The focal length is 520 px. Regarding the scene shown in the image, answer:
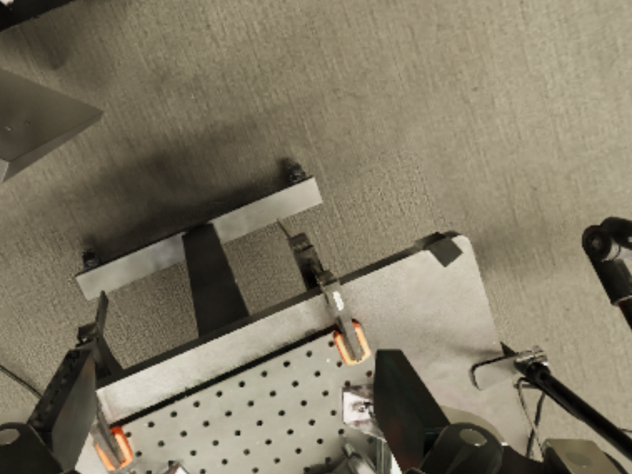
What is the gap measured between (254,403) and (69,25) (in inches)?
37.06

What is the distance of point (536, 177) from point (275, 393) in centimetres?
116.8

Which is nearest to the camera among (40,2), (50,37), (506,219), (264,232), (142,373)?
(142,373)

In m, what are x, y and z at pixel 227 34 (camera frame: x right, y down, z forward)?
(-0.208, -0.473, 1.161)

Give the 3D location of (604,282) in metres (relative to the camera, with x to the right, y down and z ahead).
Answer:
(0.240, 0.035, 0.508)

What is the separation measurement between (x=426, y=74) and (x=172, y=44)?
62.7 cm

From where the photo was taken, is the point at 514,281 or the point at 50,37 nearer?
the point at 50,37

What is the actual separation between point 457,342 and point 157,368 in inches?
12.91

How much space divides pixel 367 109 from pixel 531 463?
1.244m

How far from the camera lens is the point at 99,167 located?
1161 mm

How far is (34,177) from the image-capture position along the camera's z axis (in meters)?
1.123

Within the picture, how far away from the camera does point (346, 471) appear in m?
0.591

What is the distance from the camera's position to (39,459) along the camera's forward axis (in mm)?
101

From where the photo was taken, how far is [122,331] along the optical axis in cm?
129.5

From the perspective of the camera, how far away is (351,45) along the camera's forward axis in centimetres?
125.6

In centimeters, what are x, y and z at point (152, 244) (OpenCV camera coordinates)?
(-37.9, 1.6, 115.7)

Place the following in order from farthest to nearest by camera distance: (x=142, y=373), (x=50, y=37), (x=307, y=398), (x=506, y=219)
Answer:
(x=506, y=219) > (x=50, y=37) > (x=307, y=398) > (x=142, y=373)

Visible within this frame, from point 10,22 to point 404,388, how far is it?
3.614ft

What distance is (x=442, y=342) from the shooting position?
62.1 cm

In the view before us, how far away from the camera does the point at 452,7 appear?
1.303 m

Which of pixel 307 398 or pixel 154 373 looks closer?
pixel 154 373

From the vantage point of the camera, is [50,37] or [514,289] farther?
[514,289]

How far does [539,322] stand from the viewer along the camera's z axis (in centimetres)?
164.6
